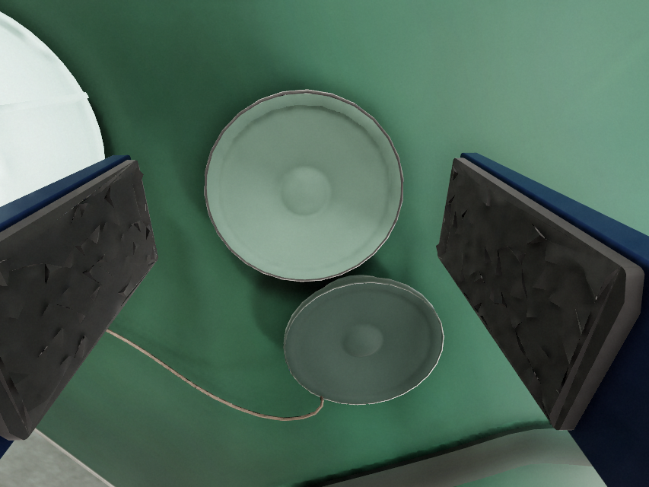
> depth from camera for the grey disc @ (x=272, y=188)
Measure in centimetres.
approx. 9.8 cm
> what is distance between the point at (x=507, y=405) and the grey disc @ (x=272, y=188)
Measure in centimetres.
approx. 14.3 cm
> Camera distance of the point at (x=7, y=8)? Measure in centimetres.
approx. 9.1 cm
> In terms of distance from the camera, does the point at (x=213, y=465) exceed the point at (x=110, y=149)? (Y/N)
Y
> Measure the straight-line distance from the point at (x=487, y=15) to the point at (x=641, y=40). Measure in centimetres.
approx. 4.3 cm
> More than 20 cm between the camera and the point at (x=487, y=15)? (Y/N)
N
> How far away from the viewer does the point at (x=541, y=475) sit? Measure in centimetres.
approx. 18.9 cm
